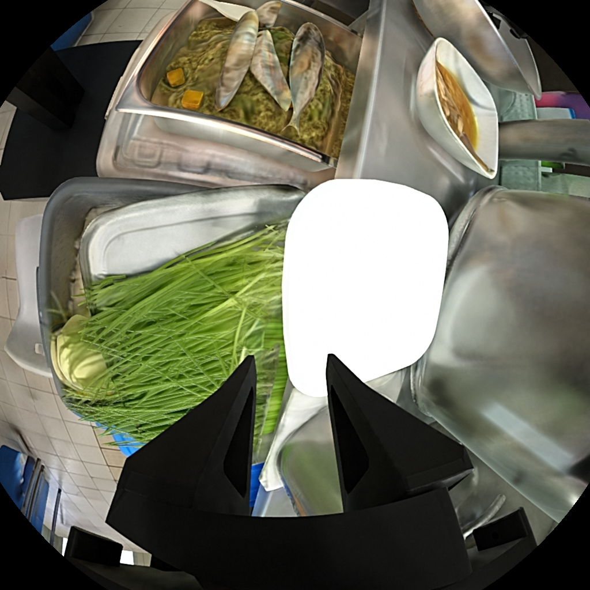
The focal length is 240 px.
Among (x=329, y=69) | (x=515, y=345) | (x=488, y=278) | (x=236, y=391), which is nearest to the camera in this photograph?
(x=236, y=391)

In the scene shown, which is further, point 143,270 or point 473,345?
point 143,270

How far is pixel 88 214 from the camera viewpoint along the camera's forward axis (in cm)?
26.3

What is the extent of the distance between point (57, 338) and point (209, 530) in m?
0.387

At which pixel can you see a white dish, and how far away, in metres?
[466, 88], 0.172 metres

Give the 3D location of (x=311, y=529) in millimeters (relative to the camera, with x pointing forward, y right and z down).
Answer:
(27, 3, 40)

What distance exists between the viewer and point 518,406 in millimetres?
118

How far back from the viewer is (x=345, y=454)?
0.080 metres

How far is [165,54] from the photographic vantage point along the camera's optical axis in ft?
0.501

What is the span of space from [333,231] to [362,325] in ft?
0.301

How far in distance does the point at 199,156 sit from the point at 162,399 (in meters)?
0.347

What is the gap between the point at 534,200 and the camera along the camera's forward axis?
145 millimetres

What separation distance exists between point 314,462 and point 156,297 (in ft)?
0.809

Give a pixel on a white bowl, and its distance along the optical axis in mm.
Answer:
(355, 290), 206 mm

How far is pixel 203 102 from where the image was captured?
0.668 ft

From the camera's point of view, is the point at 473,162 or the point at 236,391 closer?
the point at 236,391

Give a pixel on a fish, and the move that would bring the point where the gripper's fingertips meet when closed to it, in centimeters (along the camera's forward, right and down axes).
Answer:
(240, 61), offset (5.5, -5.6, -28.2)

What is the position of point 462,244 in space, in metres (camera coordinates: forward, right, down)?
(0.195, 0.167, -0.050)

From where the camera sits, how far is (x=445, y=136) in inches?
6.53

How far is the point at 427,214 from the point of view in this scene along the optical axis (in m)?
0.168
